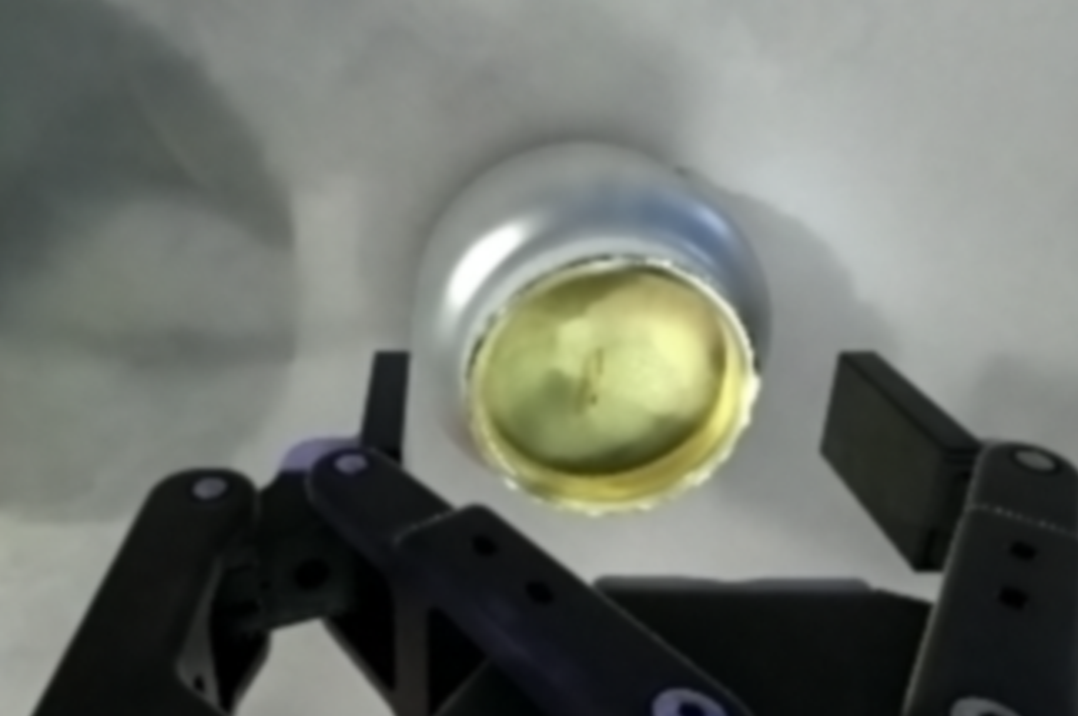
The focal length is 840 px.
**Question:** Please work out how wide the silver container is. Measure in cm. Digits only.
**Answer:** 7.5

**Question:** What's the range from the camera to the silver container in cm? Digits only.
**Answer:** 17.7

